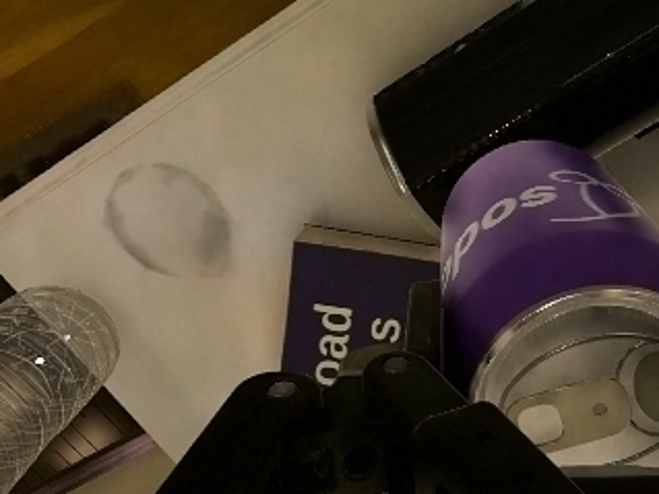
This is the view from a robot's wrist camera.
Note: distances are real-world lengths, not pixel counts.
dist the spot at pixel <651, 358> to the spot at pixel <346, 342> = 23.8 centimetres
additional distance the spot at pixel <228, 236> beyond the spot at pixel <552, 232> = 24.1 centimetres
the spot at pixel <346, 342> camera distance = 35.7 centimetres
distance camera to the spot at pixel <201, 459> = 10.0 centimetres
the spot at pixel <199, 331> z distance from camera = 40.1 centimetres
